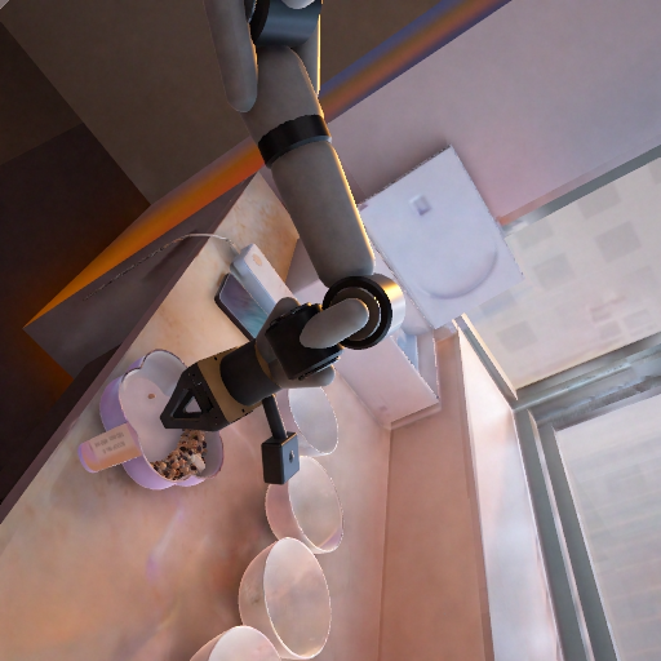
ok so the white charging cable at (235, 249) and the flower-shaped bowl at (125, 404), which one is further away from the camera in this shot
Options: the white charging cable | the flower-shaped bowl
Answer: the white charging cable
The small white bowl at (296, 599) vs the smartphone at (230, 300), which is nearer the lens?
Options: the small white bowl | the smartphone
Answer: the small white bowl
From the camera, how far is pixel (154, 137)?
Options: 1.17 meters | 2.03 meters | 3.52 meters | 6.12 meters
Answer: 2.03 meters
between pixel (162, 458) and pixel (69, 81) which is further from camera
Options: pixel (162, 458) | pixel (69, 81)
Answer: pixel (69, 81)
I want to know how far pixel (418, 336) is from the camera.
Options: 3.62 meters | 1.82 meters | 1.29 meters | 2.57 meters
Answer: 1.29 meters
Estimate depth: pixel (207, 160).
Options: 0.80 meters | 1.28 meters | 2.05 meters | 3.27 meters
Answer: 2.05 meters
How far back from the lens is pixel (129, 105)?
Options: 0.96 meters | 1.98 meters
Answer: 1.98 meters
